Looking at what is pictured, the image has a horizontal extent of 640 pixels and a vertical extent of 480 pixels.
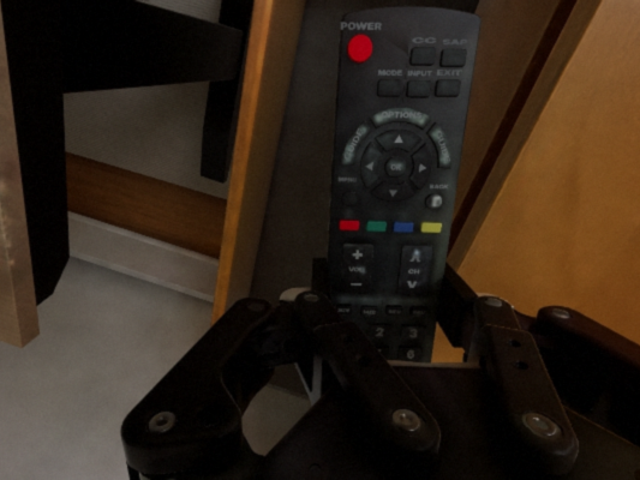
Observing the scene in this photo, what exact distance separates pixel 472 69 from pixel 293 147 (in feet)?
1.76

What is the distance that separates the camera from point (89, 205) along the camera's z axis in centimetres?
113.2

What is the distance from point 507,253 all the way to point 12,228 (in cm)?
40.2

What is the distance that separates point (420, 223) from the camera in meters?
0.14

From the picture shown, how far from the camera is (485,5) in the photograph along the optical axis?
315 millimetres

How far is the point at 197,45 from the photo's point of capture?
57.1 cm

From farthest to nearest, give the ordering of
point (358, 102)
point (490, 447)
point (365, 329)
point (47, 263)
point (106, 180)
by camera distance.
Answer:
1. point (106, 180)
2. point (47, 263)
3. point (365, 329)
4. point (358, 102)
5. point (490, 447)

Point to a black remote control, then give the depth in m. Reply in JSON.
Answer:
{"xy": [412, 57], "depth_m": 0.122}

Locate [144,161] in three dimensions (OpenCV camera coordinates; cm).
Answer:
(-52.6, -23.5, 102.9)

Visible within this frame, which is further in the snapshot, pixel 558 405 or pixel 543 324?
pixel 543 324

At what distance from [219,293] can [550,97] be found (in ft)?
1.73

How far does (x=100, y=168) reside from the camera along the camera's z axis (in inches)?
41.97

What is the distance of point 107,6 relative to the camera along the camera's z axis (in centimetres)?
35.9

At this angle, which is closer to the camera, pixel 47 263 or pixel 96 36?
pixel 96 36

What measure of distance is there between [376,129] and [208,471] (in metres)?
0.11

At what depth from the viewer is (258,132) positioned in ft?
1.62

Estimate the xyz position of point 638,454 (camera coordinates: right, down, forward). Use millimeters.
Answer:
(62, 42, 72)

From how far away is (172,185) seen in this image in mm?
1056
